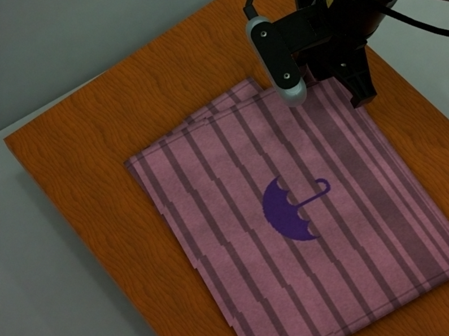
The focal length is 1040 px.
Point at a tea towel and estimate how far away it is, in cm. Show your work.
Pixel: (343, 250)
Endpoints: (199, 275), (395, 150)
Apparent size = sqrt((395 - 199)^2 + (275 - 150)^2) = 232 px
Real size ≈ 22.9 cm
Distance = focal length * real size / apparent size = 1040 * 22.9 / 232 = 102.7 cm
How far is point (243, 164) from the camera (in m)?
1.023
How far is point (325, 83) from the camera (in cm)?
108.0
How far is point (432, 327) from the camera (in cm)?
94.0
